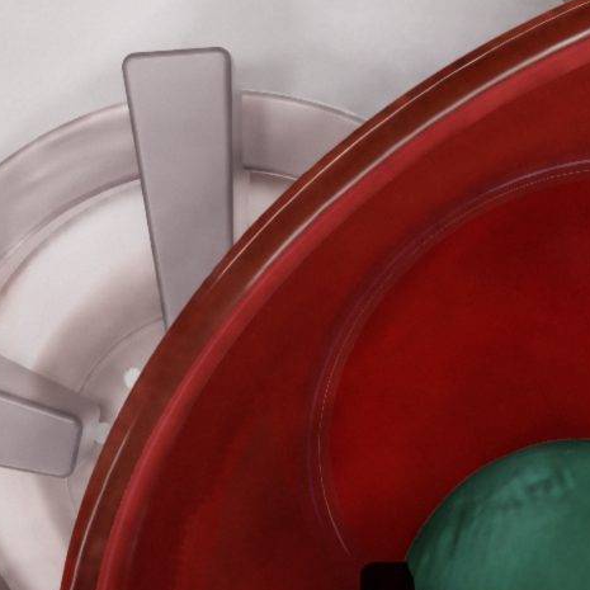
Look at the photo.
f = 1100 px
From the viewpoint, point [89, 118] is farther than point [542, 78] by approximately 3.7 inches.
The z-distance from the camera to point [311, 24] is 7.7 inches.
Of point [494, 164] and point [288, 108], the shallower in depth is point [494, 164].
Between point [194, 513] and point [376, 476], the one more in the foreground is point [194, 513].
